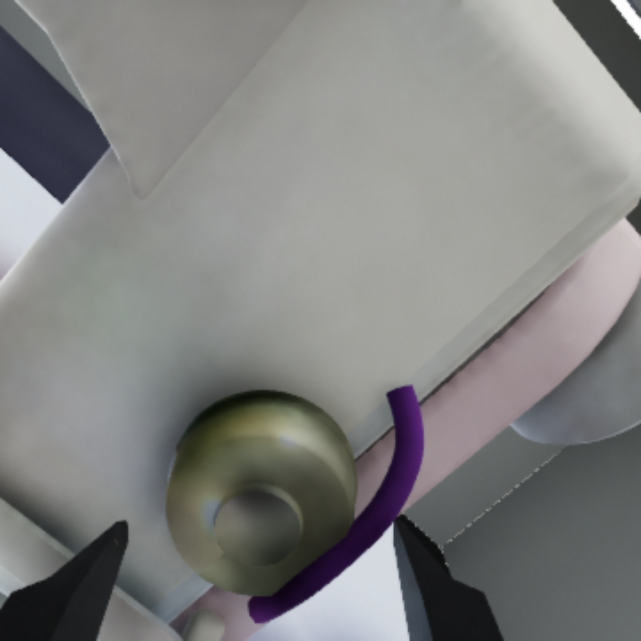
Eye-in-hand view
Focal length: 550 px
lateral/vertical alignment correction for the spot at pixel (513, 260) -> 7 centimeters to the right; 7 centimeters up
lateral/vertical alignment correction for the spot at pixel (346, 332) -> 2 centimeters to the right; 5 centimeters up
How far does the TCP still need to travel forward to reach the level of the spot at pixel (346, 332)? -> 2 centimeters
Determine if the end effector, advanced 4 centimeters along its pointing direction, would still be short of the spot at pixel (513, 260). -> no
